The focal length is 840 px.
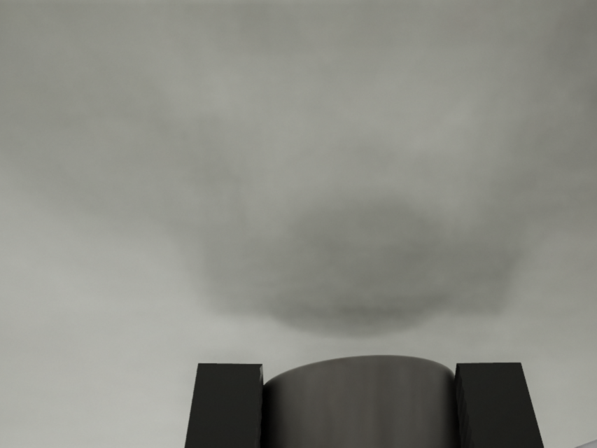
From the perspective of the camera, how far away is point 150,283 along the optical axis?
0.352 feet

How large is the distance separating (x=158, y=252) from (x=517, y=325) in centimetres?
5.1

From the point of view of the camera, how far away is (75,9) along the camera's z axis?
70mm

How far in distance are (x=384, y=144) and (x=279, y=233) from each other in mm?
19

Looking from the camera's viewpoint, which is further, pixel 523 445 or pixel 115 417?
pixel 115 417

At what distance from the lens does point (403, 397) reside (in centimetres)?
9.6

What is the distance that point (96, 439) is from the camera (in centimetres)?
15.3

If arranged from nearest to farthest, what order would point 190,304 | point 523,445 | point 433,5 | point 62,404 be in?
point 433,5 < point 523,445 < point 190,304 < point 62,404

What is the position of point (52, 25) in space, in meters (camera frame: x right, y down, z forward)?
(-0.021, -0.017, 0.072)

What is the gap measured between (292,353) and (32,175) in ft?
0.165

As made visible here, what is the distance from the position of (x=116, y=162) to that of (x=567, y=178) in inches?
1.87

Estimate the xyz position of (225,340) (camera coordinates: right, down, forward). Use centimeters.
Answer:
(-1.0, 1.7, 12.0)

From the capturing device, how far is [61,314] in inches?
4.49

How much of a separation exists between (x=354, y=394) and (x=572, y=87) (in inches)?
1.63

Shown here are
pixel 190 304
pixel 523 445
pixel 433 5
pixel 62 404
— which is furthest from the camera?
pixel 62 404

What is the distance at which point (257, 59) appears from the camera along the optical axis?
0.246ft

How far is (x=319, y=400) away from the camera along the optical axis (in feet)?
0.315

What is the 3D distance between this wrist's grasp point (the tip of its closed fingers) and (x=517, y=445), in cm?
2.3

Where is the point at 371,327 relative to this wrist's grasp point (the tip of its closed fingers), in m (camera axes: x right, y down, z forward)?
(0.003, -0.010, 0.010)

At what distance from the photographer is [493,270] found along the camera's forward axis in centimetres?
10.4

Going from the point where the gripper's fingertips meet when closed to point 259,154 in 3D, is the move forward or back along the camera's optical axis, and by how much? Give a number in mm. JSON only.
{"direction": "back", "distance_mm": 21}

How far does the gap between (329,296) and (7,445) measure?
0.261 ft

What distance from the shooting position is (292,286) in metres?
0.108

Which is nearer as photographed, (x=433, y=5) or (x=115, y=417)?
(x=433, y=5)

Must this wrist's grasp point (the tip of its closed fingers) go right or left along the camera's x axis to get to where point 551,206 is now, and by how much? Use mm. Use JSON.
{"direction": "right", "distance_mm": 21}

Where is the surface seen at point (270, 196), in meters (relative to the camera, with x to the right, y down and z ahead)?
(-0.003, -0.003, 0.092)

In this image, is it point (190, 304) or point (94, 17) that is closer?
point (94, 17)
